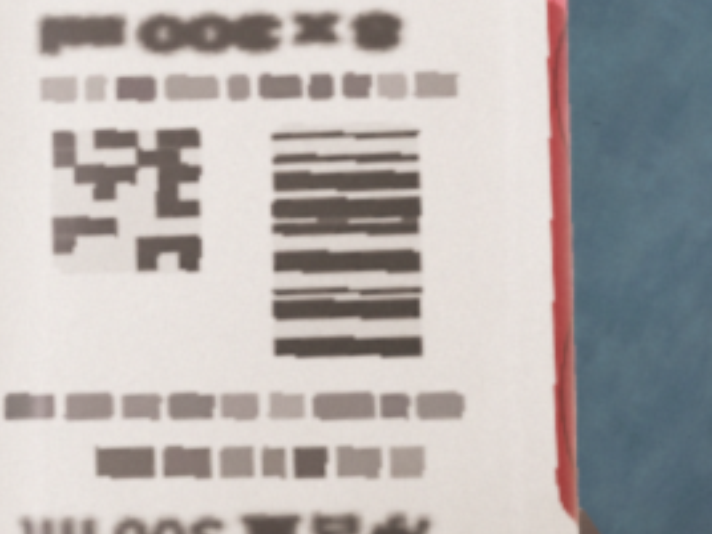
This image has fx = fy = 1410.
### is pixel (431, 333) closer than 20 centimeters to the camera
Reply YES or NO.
YES

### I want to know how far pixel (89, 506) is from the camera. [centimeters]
Estimated at 11.7 centimeters.

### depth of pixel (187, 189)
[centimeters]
Looks like 12.2 centimeters.

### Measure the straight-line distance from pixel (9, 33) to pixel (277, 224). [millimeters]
Around 29 millimeters, point to point.

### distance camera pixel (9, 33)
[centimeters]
I'd estimate 12.2 centimeters.

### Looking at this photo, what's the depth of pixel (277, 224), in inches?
Around 4.8 inches.

